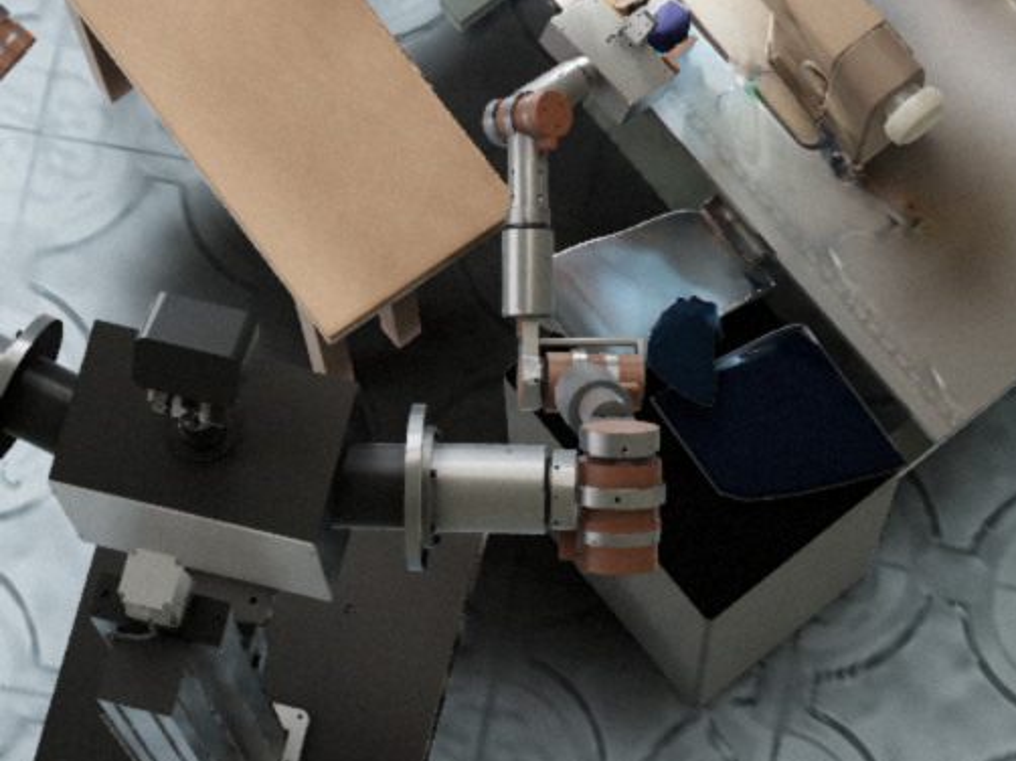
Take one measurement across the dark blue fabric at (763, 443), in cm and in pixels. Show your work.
True size ≈ 20.8 cm
Endpoints: (710, 483), (847, 382)
Size in pixels = √((847 - 710)² + (483 - 382)²) = 170 px
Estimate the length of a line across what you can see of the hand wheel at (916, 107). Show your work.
True size ≈ 7.6 cm
Endpoints: (888, 135), (935, 89)
Size in pixels = √((935 - 888)² + (135 - 89)²) = 66 px
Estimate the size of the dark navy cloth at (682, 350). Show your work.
True size ≈ 11.5 cm
Endpoints: (678, 392), (689, 297)
Size in pixels = √((689 - 678)² + (392 - 297)²) = 96 px
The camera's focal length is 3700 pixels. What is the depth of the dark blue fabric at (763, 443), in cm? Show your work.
Distance = focal length · true size / size in pixels = 3700 · 20.8 / 170 = 452.7 cm
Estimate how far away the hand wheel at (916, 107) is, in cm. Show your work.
Distance = focal length · true size / size in pixels = 3700 · 7.6 / 66 = 426.1 cm
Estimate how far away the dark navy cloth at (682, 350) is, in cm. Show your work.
Distance = focal length · true size / size in pixels = 3700 · 11.5 / 96 = 443.2 cm
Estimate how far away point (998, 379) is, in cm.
438.4
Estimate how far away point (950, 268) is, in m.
4.420
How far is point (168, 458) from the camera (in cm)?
381.8
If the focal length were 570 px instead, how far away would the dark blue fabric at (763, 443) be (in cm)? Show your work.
Distance = focal length · true size / size in pixels = 570 · 20.8 / 170 = 69.7 cm
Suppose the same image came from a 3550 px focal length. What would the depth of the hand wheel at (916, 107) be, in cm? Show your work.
Distance = focal length · true size / size in pixels = 3550 · 7.6 / 66 = 408.8 cm
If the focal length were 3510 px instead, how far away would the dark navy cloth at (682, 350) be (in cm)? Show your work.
Distance = focal length · true size / size in pixels = 3510 · 11.5 / 96 = 420.5 cm
